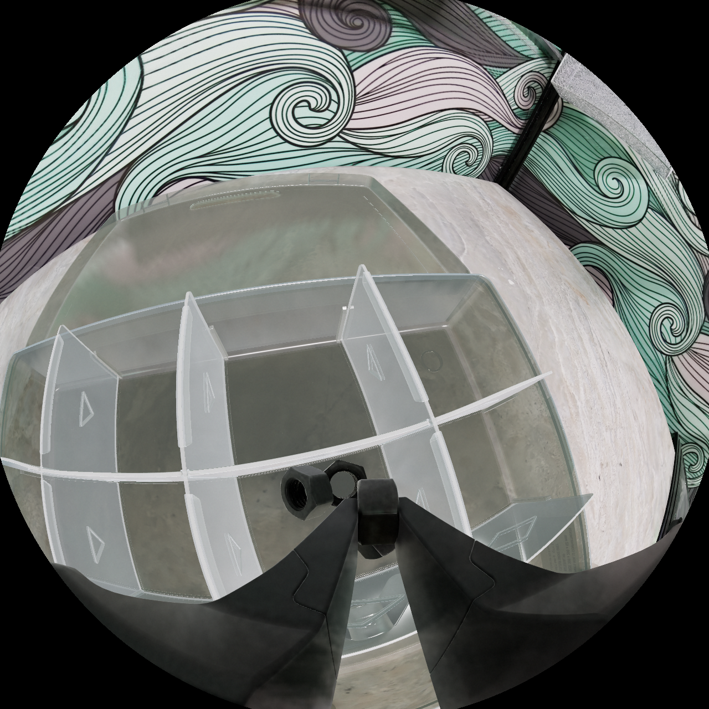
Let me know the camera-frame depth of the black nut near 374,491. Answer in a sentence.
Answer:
The picture puts the black nut near 374,491 at a depth of 65 mm.
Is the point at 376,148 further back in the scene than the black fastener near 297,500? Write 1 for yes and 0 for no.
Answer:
1
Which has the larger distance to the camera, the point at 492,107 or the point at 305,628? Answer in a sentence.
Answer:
Of the two, the point at 492,107 and the point at 305,628, the farther is the point at 492,107.
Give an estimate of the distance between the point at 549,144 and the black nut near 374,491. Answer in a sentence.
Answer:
Between the point at 549,144 and the black nut near 374,491, the distance is 688 mm.
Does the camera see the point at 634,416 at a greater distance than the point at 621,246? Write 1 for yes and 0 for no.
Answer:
0
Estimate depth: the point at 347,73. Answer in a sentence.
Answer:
The distance from the camera to the point at 347,73 is 178 mm.
